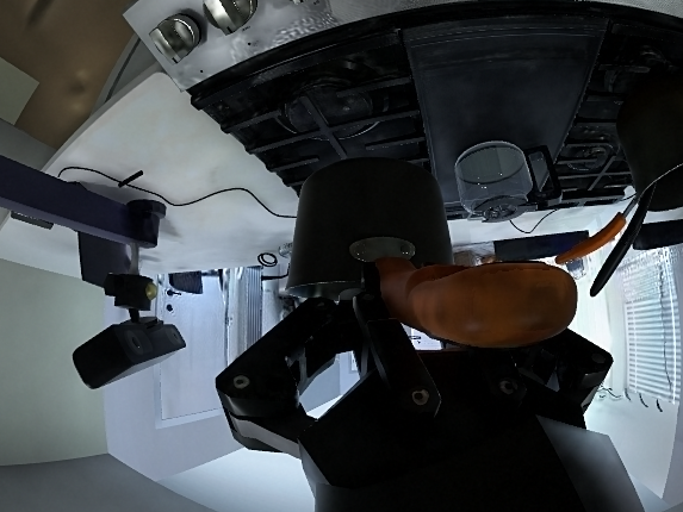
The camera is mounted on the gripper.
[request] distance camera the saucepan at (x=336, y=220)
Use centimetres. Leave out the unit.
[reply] 24.5
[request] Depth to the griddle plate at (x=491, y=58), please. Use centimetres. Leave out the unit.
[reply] 26.3
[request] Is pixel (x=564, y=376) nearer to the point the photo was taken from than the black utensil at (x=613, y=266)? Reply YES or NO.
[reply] YES
